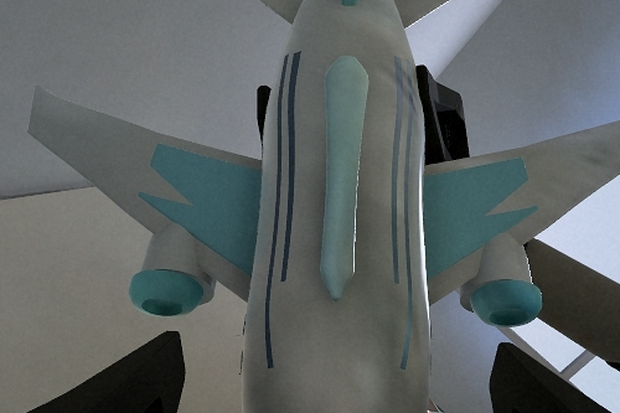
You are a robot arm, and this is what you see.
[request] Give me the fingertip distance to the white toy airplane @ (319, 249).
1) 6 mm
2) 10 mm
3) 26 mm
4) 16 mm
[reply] 3
